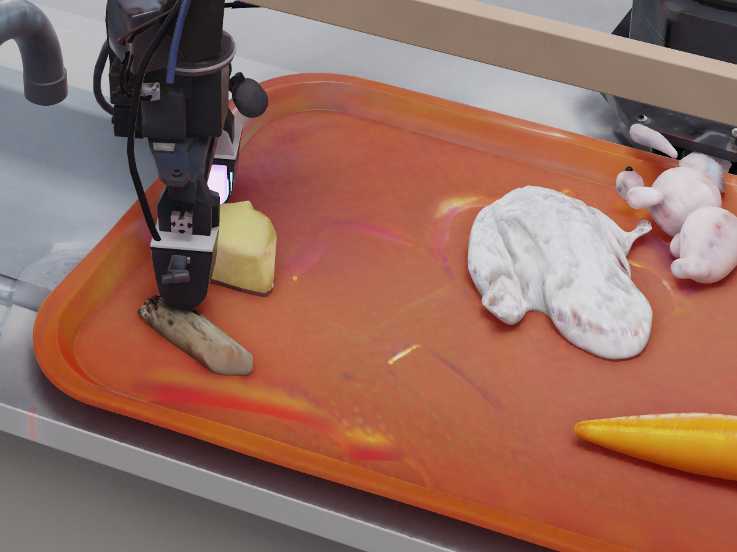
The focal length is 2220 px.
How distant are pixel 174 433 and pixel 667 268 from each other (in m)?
0.27

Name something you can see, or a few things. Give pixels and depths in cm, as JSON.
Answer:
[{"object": "pink plush animal", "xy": [719, 252], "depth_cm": 109.3}]

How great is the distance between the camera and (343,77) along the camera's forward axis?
1.23 meters

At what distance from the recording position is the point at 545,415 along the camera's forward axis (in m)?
1.02

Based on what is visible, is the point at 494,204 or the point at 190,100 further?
the point at 494,204

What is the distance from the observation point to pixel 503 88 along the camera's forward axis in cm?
126.8

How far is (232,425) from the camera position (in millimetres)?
1013

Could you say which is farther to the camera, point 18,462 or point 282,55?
point 282,55

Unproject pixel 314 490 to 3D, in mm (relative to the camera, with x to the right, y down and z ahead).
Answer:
(-24, 96, 990)

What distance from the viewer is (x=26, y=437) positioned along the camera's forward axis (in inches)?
40.82

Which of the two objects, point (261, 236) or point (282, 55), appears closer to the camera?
point (261, 236)

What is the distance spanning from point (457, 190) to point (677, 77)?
40.0cm

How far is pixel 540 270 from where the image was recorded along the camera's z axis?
1088mm

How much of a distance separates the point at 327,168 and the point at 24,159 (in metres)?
0.19

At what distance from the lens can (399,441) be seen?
1008mm

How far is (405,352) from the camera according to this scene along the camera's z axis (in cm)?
105.9

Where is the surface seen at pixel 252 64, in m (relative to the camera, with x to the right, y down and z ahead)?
(-0.067, -0.122, 1.274)

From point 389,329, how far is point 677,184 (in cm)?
17.0
